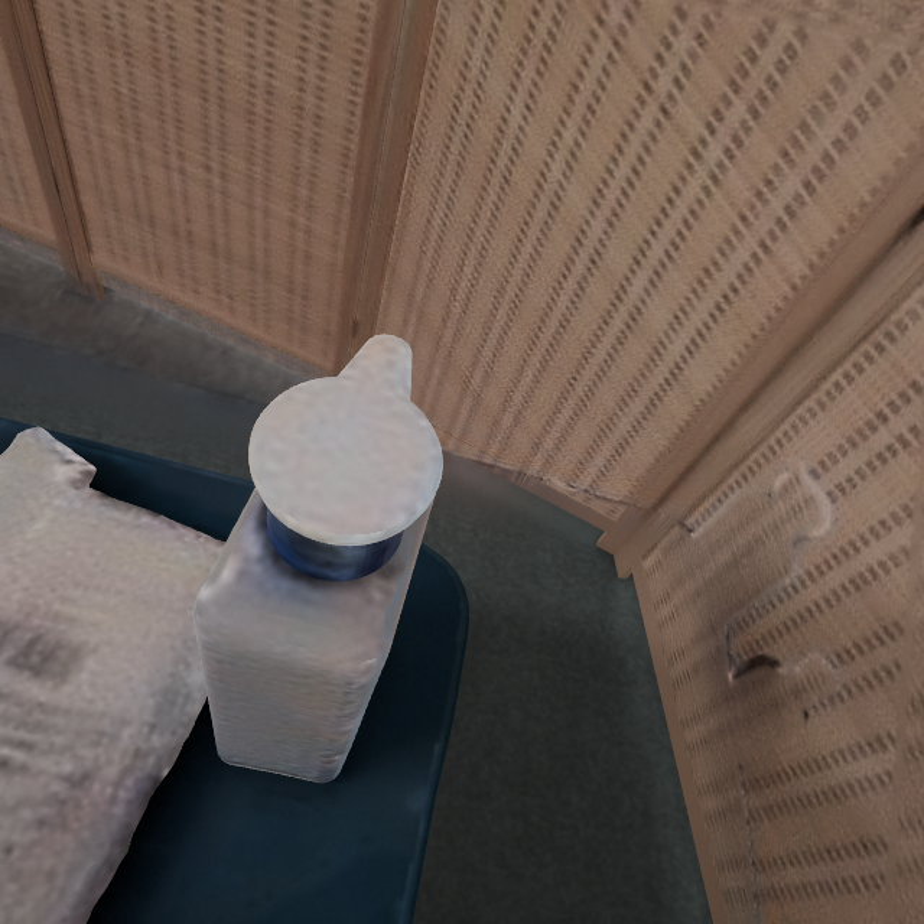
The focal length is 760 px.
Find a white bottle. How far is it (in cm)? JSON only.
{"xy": [269, 689], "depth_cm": 19.4}
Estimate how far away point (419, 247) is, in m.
0.96
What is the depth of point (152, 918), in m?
0.25
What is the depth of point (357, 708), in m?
0.20
